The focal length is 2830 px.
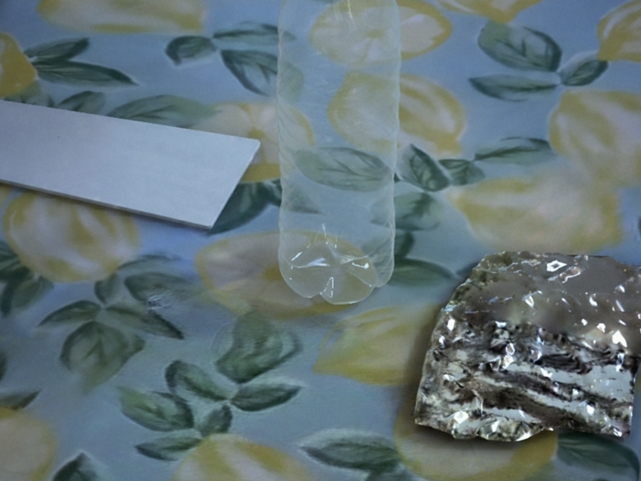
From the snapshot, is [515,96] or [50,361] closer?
[50,361]

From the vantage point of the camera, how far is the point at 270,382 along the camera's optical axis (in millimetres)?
1330

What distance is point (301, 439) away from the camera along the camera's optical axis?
4.262ft

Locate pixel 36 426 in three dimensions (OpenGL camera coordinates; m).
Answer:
(-0.131, -0.086, -1.305)

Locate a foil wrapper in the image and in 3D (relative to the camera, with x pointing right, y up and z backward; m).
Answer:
(601,321), at (0.134, -0.039, -1.350)

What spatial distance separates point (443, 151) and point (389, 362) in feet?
0.568

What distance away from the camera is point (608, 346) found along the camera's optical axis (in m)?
1.339

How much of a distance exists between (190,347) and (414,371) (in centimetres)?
10.7

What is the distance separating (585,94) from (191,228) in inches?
9.37

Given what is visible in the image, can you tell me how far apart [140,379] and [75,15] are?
0.314 m

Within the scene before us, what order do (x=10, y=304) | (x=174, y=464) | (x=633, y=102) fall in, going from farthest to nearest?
(x=633, y=102) → (x=10, y=304) → (x=174, y=464)

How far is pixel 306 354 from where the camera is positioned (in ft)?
4.418

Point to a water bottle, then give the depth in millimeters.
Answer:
(343, 178), 1322 millimeters

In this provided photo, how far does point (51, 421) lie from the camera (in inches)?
51.49

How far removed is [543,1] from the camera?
1.588 meters

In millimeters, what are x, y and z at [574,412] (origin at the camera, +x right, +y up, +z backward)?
(117, -79, -1310)

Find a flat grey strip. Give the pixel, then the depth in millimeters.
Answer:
(155,163), 1461 millimeters

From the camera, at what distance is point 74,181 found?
1448 mm

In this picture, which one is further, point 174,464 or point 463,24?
point 463,24

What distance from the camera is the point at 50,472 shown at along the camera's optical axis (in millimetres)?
1281
